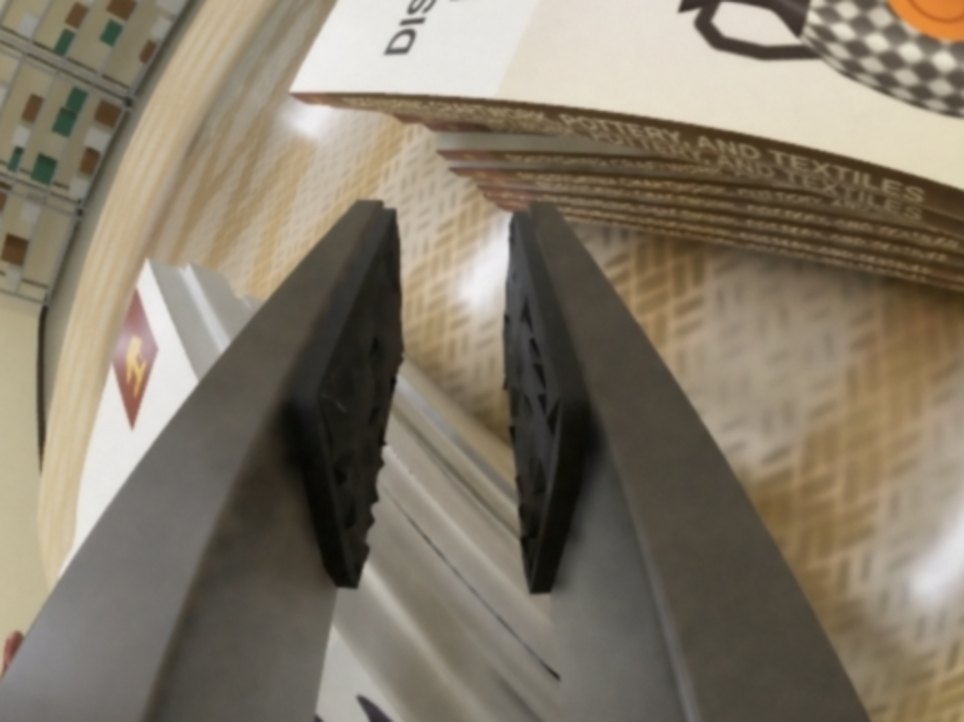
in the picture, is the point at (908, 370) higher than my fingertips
No.

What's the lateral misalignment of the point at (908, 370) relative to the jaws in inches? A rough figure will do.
5 in to the right.

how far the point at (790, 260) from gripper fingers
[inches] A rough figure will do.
5 in.

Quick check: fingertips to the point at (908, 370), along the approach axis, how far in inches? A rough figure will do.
1 in.

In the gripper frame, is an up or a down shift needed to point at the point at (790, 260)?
Down.

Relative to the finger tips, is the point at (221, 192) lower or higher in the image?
Higher.

